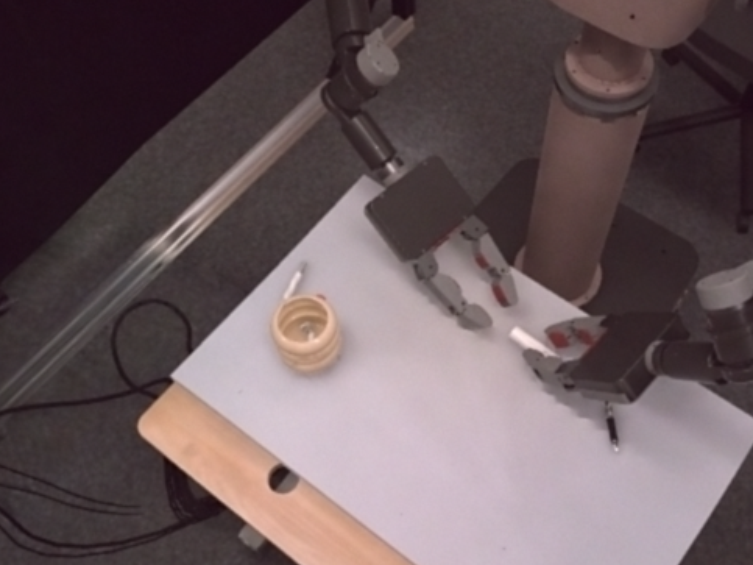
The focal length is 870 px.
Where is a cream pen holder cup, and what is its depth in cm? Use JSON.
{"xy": [306, 353], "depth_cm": 132.4}
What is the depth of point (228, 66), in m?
2.510
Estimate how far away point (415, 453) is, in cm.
133.9
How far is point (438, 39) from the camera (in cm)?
259.3
